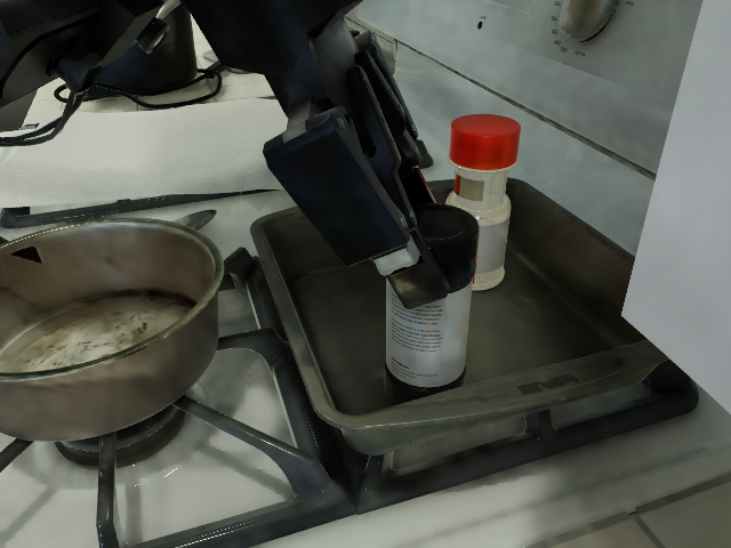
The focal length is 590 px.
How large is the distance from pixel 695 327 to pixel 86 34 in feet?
0.763

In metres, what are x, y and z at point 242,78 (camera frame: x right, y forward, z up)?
(-0.202, 0.977, 0.322)

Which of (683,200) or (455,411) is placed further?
(455,411)

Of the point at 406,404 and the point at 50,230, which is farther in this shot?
the point at 50,230

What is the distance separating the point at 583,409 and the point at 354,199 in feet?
0.900

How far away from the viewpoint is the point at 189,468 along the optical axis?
0.367 metres

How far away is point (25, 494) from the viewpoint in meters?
0.352

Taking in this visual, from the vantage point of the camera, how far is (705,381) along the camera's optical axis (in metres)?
0.099

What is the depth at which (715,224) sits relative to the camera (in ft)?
0.301

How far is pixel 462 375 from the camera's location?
31.8cm

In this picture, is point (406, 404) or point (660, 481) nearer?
point (406, 404)

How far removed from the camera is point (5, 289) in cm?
37.8

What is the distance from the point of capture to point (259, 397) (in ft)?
1.371

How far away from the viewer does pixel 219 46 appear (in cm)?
21.7

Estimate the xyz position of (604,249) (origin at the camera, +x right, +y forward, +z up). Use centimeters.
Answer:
(15.3, 38.0, 1.6)

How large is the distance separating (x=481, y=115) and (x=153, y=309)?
0.257 metres

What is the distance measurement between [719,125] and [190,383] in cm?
30.2
